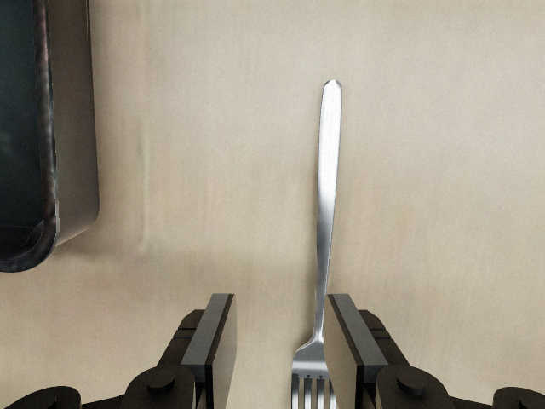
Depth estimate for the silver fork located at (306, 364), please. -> Approximately 0.164m.
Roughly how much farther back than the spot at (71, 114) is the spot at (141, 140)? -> It's 0.022m deeper.
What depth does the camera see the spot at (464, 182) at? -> 0.145m, roughly.
